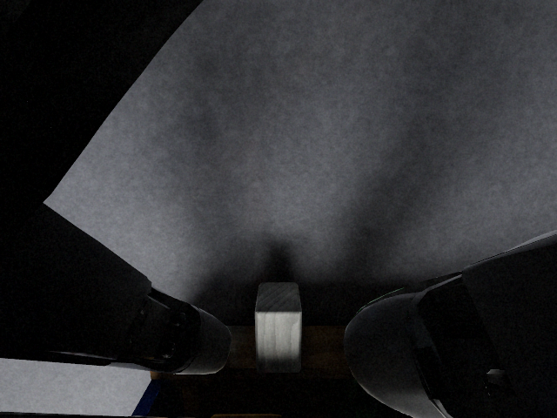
Of the spot at (x=206, y=360) and the spot at (x=351, y=314), which one is farther from the camera?
The spot at (x=351, y=314)
Distance of the spot at (x=336, y=284) from the lens? I need it in centimeters. Round it.
11 centimetres
distance camera the spot at (x=57, y=188)
I need it in centimeters. Round it.
10 centimetres
What depth would a depth sensor at the camera report for the spot at (x=384, y=121)? I need it in centimeters. Round it.
9 centimetres
